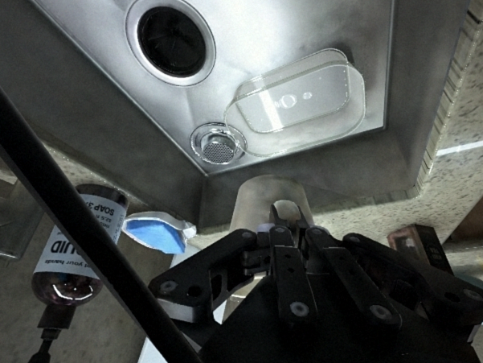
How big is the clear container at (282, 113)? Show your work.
Real size: about 20.7 cm
Opposite edges: (230, 134), (365, 80)
Size in pixels = sqrt((365 - 230)^2 + (134 - 80)^2) = 145 px
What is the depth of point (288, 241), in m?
0.12
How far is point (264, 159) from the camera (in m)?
0.51
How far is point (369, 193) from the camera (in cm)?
38.9
